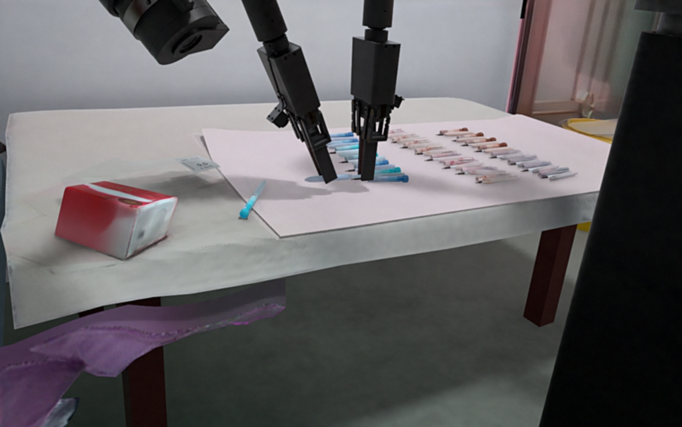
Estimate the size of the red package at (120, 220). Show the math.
Physical size ≈ 13.8 cm
Opposite edges: (60, 207), (167, 231)
Size in pixels = sqrt((167 - 60)^2 + (231 - 207)^2) = 110 px
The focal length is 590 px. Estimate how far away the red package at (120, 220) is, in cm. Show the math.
Distance from the camera = focal length * physical size / size in pixels = 590 * 13.8 / 110 = 74.0 cm
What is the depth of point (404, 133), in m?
1.377
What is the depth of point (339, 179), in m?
0.991
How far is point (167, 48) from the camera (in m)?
0.492
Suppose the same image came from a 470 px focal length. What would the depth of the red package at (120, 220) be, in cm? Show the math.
Distance from the camera = focal length * physical size / size in pixels = 470 * 13.8 / 110 = 59.0 cm
